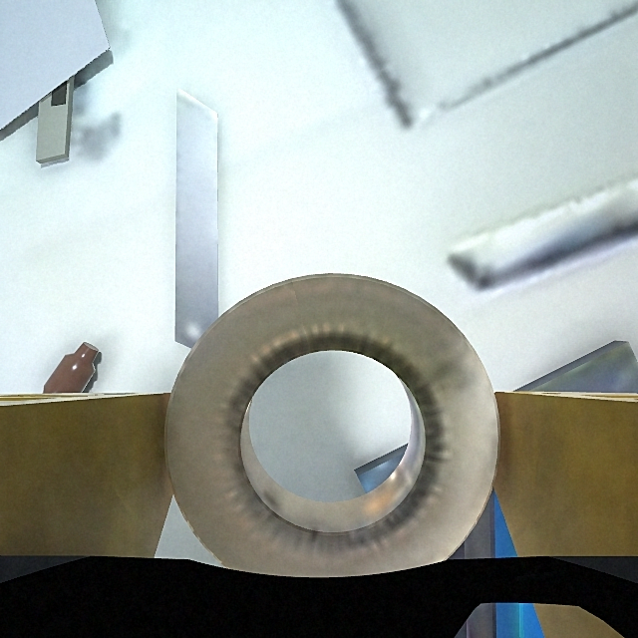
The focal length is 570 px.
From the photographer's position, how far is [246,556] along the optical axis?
0.091 m

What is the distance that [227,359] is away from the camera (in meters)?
0.089

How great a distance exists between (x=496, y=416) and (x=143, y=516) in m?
0.056

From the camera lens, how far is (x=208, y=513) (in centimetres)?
9.1

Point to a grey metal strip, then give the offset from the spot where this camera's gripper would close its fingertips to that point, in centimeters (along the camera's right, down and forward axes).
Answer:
(199, 292), offset (-4.7, -2.8, 11.2)

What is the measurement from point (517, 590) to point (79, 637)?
0.041 ft

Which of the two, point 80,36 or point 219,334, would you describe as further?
point 80,36

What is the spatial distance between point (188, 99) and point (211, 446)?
16.0 centimetres

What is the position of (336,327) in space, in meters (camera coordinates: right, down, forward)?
(0.003, 0.001, 0.089)

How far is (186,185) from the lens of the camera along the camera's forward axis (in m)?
0.210

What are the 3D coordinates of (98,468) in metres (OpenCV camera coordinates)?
(-0.026, 0.018, 0.067)

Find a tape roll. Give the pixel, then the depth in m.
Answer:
(460, 413), 0.090 m

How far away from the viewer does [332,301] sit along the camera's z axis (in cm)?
8.9

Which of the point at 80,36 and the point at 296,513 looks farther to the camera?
the point at 80,36

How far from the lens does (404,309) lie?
8.9 centimetres

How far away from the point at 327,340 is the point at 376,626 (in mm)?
72

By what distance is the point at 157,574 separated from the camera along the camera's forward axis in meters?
0.016

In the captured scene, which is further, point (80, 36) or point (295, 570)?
point (80, 36)

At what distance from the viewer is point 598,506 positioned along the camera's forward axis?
6.3 cm
